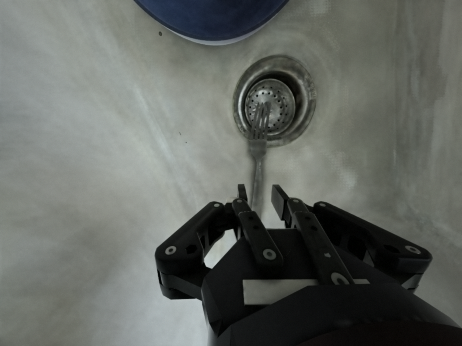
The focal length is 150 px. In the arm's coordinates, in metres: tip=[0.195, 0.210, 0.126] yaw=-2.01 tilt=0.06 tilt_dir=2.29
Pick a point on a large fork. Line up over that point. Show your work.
Large fork: at (258, 151)
Going straight down, the gripper lands at: (250, 170)
Error right in the picture ~ 0.011 m
Error up in the picture ~ 0.029 m
Picture right, in the arm's axes = (cos(yaw), sin(yaw)) = (cos(-2.01), sin(-2.01)) = (-0.425, -0.905)
Picture up, in the arm's axes = (-sin(yaw), cos(yaw)) = (0.905, -0.425)
Move = error right * picture right + error up * picture up = 0.011 * (-0.425, -0.905) + 0.029 * (0.905, -0.425) = (0.022, -0.022) m
Goal = tip + move = (0.195, 0.210) + (0.022, -0.022) = (0.217, 0.188) m
Distance to move = sqrt(0.022**2 + (-0.022)**2) = 0.031 m
Lined up already (within 0.02 m)? 0.031 >= 0.02, so no
